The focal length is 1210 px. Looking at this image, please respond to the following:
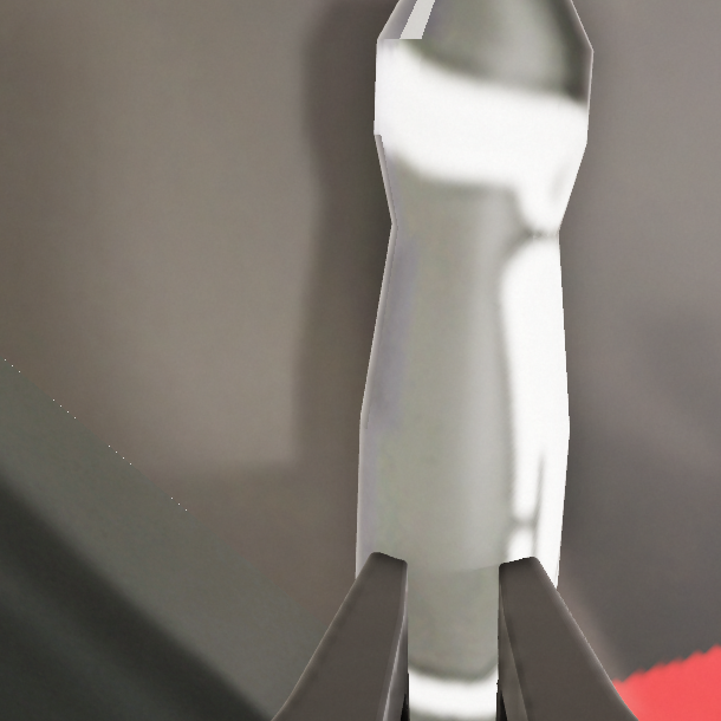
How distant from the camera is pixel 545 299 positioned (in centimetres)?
11.2

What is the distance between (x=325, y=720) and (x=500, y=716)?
0.032 metres

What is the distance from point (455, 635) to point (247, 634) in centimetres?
4.4

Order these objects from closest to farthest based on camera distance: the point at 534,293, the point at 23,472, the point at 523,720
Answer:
the point at 523,720 → the point at 534,293 → the point at 23,472

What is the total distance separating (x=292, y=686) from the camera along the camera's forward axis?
15.3 cm

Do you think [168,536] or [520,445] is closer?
[520,445]

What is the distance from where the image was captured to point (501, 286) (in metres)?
0.110

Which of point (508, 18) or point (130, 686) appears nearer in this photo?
point (508, 18)

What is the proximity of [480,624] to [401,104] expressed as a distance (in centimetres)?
4.9

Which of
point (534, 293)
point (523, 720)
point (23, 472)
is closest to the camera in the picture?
point (523, 720)

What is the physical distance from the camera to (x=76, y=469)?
0.490 feet

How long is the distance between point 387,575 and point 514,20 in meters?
0.050

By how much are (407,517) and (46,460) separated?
55mm

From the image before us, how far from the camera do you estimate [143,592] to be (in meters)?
0.152

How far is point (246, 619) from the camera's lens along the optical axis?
0.497 ft

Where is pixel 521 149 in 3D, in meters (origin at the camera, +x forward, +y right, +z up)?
(0.106, 0.014, 0.018)

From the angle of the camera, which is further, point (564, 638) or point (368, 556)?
point (368, 556)

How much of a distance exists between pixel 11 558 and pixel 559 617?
0.257 feet

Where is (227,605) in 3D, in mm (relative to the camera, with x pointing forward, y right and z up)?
(151, -17, -31)

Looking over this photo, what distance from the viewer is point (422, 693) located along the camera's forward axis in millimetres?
118

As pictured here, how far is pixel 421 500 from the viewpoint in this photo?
0.113 metres

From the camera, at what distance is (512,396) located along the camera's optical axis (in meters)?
0.111

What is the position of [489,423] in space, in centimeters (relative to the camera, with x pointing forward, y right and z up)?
(11.1, 1.2, -0.6)
